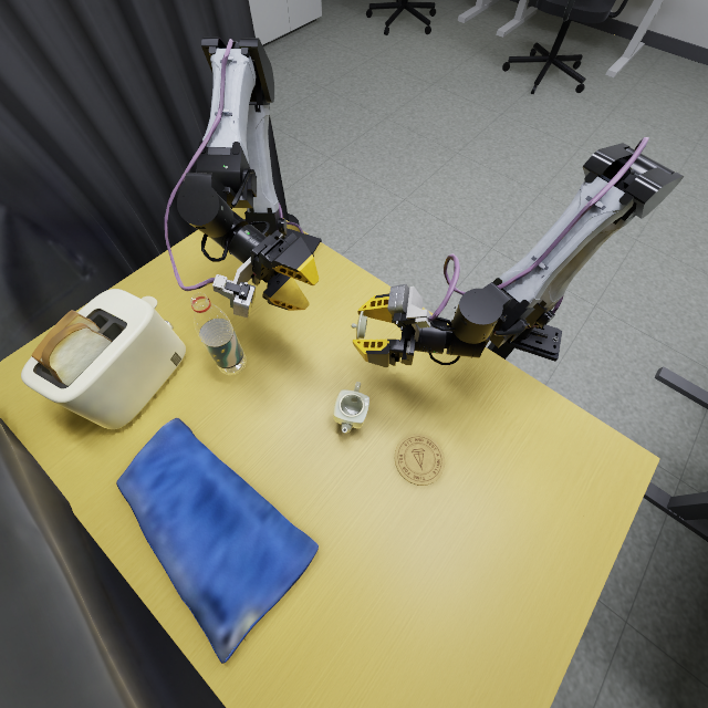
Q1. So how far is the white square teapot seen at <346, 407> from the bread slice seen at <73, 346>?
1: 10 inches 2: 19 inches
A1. 2

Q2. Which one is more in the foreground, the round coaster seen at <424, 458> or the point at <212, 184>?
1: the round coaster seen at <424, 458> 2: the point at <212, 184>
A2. 2

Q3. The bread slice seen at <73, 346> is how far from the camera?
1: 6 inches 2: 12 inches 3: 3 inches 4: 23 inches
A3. 4

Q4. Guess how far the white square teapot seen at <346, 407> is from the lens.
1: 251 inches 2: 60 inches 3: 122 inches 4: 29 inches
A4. 4

